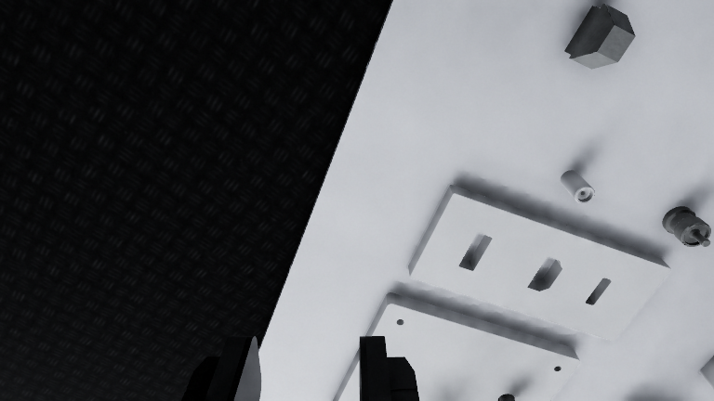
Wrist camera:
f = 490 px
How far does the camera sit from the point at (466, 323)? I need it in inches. Maybe 9.7 in.
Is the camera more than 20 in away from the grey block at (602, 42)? nope
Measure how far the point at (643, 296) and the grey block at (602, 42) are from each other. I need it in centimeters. 13.4 cm or so.
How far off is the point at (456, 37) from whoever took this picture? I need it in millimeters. About 189 mm.
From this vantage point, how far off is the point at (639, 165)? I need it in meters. 0.213 m, roughly.
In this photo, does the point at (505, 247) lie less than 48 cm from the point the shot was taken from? yep
